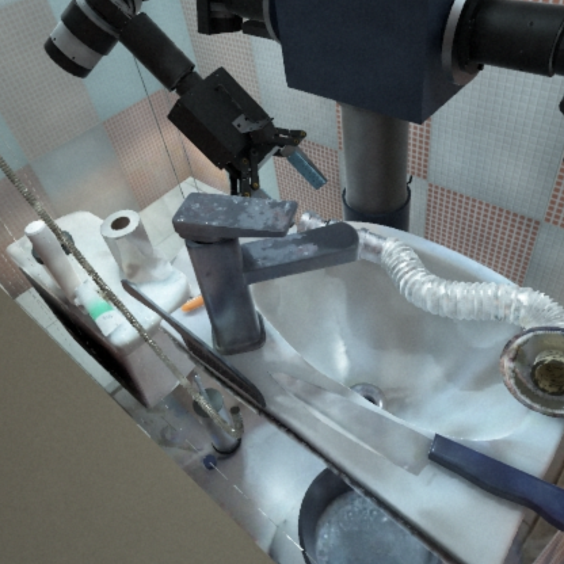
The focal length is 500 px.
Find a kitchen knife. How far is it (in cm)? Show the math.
Position in the image: (515, 481)
Opposite edges: (422, 470), (437, 433)
Apparent size = sqrt((437 - 422)^2 + (470 - 433)^2) = 40 px
Actual size: about 3.5 cm
Distance from the camera = focal length * actual size / apparent size = 500 * 3.5 / 40 = 43.8 cm
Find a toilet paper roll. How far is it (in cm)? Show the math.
Position in the image: (138, 250)
Opposite edges: (111, 214), (154, 280)
Apparent size = sqrt((154 - 111)^2 + (280 - 214)^2) = 79 px
Actual size: about 18.2 cm
Distance from the camera = focal length * actual size / apparent size = 500 * 18.2 / 79 = 115.2 cm
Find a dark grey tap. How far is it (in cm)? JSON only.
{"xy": [232, 324], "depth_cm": 55.2}
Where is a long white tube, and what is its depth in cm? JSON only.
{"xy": [58, 263], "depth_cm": 104.0}
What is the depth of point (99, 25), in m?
0.590
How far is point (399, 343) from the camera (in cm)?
69.2
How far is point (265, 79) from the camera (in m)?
1.893
